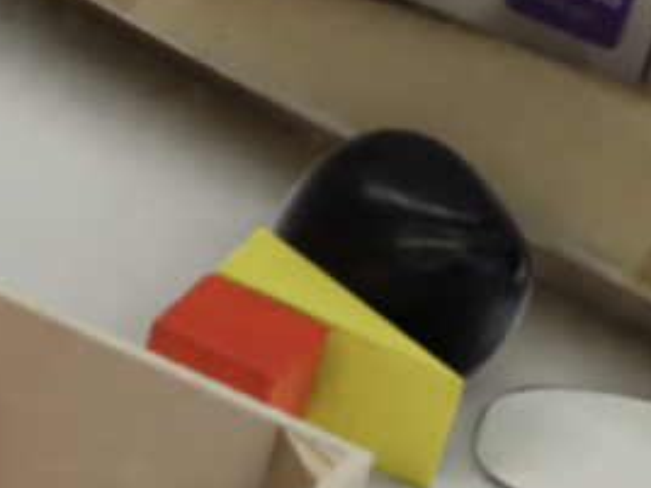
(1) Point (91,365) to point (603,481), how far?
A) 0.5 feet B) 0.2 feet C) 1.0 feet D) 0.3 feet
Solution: A)
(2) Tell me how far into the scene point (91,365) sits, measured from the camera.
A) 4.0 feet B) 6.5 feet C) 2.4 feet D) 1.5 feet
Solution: A)
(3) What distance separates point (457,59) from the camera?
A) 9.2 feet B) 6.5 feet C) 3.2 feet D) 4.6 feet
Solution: D)
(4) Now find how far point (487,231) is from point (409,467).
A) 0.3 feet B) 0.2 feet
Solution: B)
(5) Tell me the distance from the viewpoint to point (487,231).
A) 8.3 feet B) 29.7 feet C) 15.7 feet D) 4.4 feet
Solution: D)
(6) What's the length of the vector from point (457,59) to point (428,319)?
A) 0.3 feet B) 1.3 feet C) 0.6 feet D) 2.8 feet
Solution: A)
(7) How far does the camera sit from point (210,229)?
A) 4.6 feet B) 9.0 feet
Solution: A)
